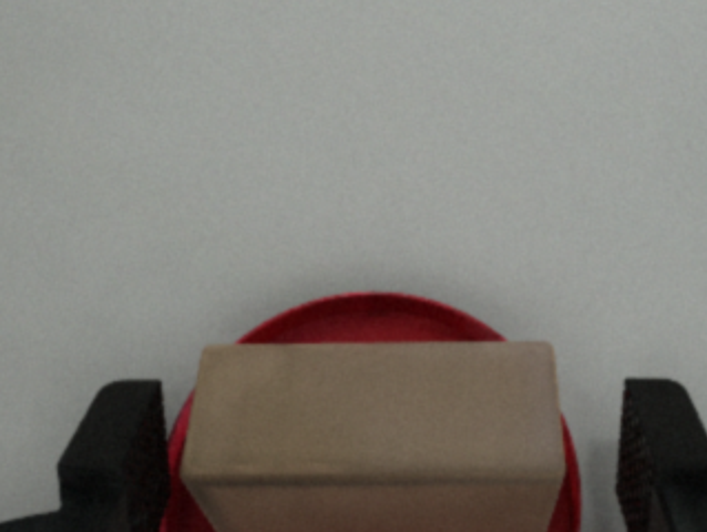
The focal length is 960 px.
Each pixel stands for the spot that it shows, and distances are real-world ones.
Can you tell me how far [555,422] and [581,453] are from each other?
0.045 meters

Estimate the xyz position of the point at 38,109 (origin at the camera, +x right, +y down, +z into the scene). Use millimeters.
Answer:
(-65, -33, 200)

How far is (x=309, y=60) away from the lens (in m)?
0.204

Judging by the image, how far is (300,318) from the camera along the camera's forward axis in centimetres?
16.6

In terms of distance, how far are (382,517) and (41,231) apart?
9.3cm

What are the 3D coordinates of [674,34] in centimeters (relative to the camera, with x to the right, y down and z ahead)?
(7.1, -5.1, 20.3)

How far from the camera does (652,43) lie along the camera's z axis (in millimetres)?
202

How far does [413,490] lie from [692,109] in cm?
11.3

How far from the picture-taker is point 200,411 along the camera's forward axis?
0.394 feet

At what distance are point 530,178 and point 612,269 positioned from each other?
0.024 m

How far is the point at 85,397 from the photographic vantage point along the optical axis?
168 mm

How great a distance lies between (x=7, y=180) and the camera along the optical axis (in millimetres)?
192

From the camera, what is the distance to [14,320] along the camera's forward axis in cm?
17.6

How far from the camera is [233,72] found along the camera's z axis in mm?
203
